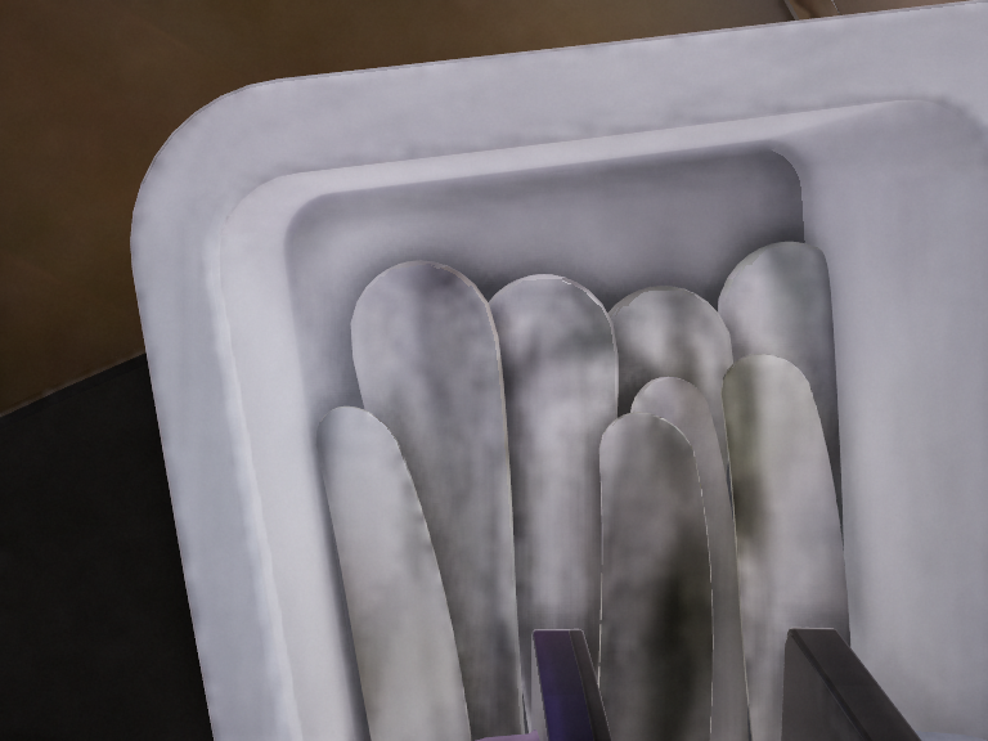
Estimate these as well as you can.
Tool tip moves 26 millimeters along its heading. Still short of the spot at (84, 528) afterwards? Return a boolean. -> false
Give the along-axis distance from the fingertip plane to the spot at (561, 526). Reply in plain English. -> Ignoring sideways offset, the spot at (561, 526) is ahead of the fingertips along the gripper's axis by 9 millimeters.
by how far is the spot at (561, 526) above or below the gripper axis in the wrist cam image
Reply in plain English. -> In the gripper frame, the vertical correction needed to align with the spot at (561, 526) is 22 millimeters up.
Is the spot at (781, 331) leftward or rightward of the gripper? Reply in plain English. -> The spot at (781, 331) lies to the gripper's right.
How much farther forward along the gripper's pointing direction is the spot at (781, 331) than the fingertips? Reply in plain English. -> The forward offset of the spot at (781, 331) from the gripper's fingertips along the tool axis is 14 millimeters.
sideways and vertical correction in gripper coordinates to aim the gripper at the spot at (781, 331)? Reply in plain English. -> To line the gripper up with the spot at (781, 331) in its own frame, it should move 16 millimeters right and 50 millimeters up.
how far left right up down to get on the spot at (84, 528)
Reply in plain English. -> For the TCP to aim directly at the spot at (84, 528), the required in-plane correction is 88 millimeters left and 21 millimeters up.
